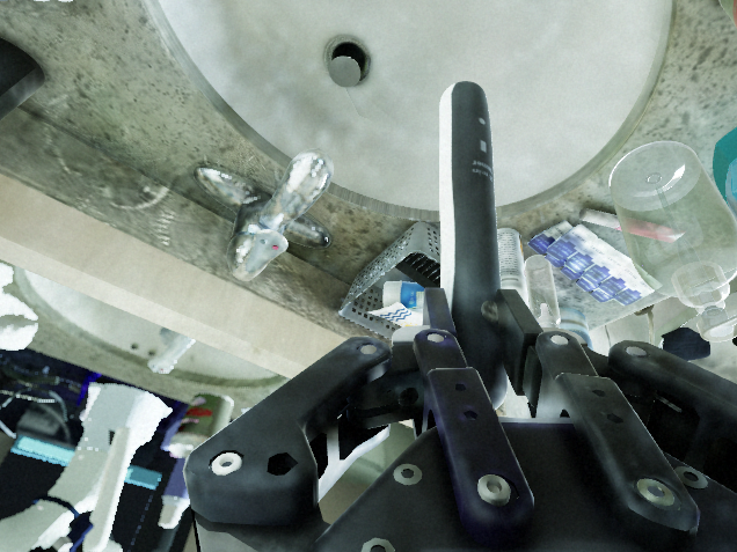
Determine whether the storage container at (421, 244) is positioned farther from the camera than the clear bottle at (664, 233). Yes.
Distance to point (94, 376) exceeds distance to point (712, 34) by how much, in millimeters? 77
Depth reading at the tap lever at (253, 260), in millimeters? 390
Depth to point (699, 137), please. (Unit: millimeters) 376
Looking at this photo, would you say point (570, 137) is nearer to the camera than point (378, 260)? Yes.
